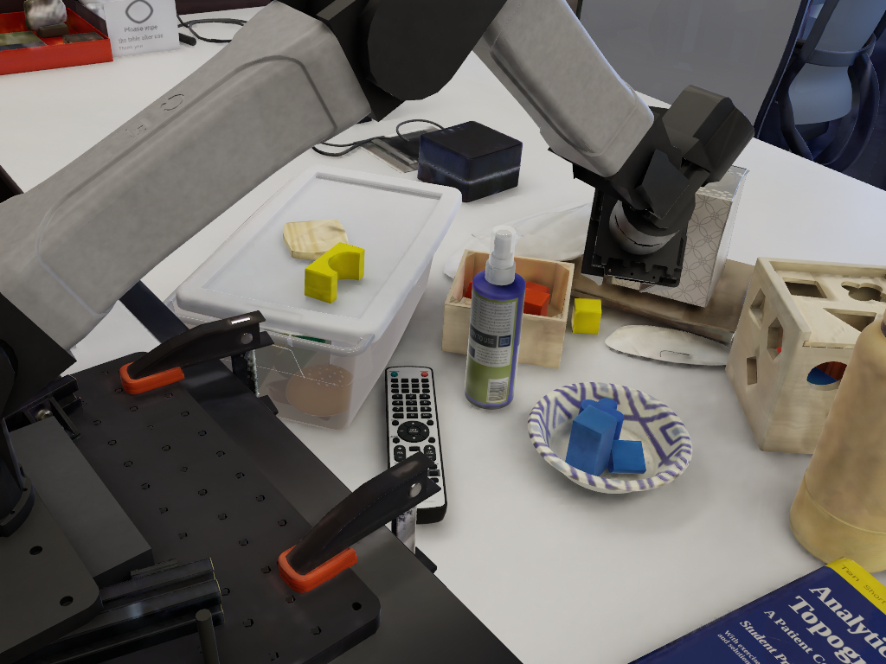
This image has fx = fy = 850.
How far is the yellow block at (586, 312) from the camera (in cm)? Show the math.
True size: about 4.1 cm
Edges: (586, 298), (586, 333)
Apparent size = 333 - 298 = 35 px
Depth = focal length * true size / apparent size = 850 * 4.1 / 35 = 99.6 cm
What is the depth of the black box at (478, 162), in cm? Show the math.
True size: about 15.7 cm
Edges: (418, 158), (520, 165)
Apparent size = sqrt((520 - 418)^2 + (165 - 158)^2) = 102 px
Depth = focal length * true size / apparent size = 850 * 15.7 / 102 = 130.8 cm
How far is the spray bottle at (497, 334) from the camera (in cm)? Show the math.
True size: about 5.0 cm
Edges: (468, 332), (520, 337)
Apparent size = sqrt((520 - 468)^2 + (337 - 332)^2) = 52 px
Depth = focal length * true size / apparent size = 850 * 5.0 / 52 = 81.7 cm
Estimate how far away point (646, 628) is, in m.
0.646
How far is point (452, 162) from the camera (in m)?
1.255
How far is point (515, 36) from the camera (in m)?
0.483
